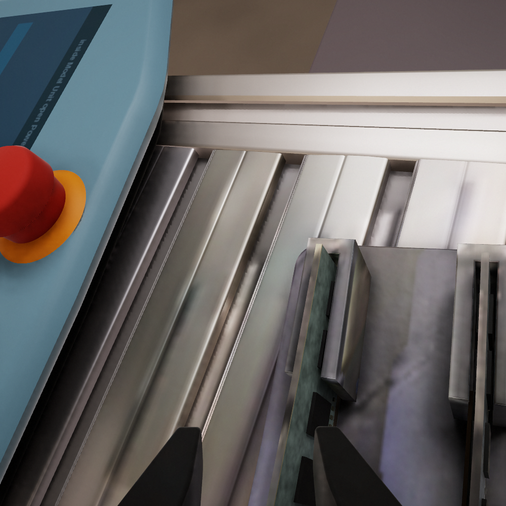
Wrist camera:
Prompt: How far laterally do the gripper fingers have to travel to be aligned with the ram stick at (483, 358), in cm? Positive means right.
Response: 4.2

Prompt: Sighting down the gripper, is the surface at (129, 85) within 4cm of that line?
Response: Nope

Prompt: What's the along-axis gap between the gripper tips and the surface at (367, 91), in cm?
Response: 12.3

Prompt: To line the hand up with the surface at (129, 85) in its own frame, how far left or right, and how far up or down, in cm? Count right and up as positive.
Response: -4.7, 5.1

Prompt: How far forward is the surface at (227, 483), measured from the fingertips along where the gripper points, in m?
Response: 0.032

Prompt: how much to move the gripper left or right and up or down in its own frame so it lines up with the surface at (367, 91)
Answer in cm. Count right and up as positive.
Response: 4.1, 4.9

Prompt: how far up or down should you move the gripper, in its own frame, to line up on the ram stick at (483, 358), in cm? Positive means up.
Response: 1.4

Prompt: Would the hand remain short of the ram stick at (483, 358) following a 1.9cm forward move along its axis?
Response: Nope

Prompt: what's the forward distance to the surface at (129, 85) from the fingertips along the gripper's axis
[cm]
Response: 12.8

